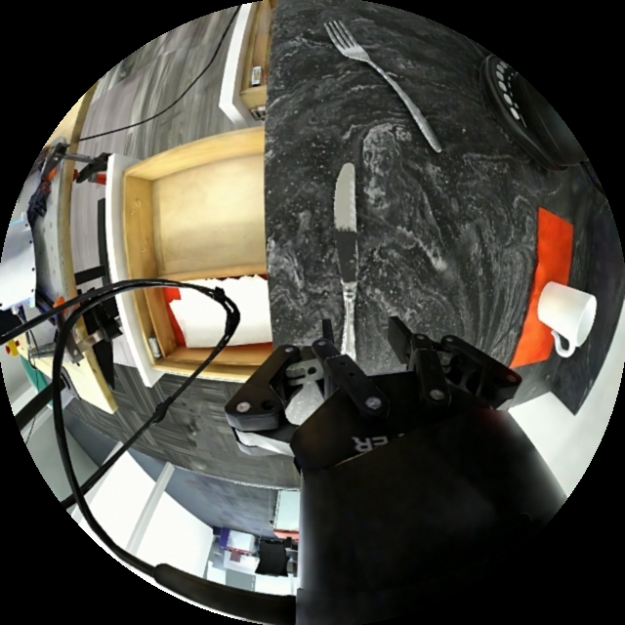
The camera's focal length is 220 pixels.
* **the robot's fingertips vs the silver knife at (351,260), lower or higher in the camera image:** lower
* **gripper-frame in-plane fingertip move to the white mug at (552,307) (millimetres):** right 292; up 19
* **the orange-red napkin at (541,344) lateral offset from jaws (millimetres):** right 349
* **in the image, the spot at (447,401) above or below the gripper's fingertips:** below
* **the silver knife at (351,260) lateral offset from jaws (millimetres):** left 4
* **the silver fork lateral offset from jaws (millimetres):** right 72
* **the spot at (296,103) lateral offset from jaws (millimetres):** left 54
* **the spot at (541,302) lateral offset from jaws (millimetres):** right 293
